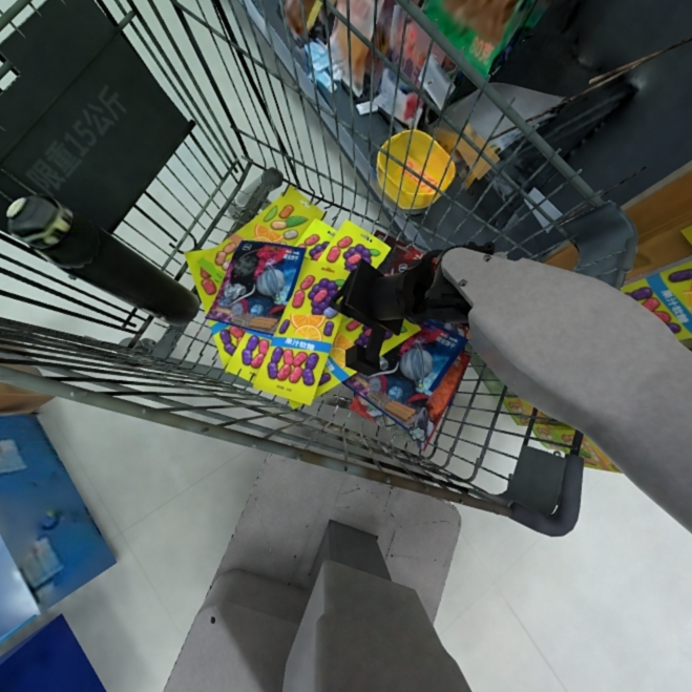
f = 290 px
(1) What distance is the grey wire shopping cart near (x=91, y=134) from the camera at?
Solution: Approximately 367 millimeters
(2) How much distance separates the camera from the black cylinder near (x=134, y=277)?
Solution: Approximately 403 millimeters
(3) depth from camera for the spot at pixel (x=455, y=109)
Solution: Approximately 818 millimeters
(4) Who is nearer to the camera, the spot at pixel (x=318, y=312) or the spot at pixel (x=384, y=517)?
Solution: The spot at pixel (x=318, y=312)
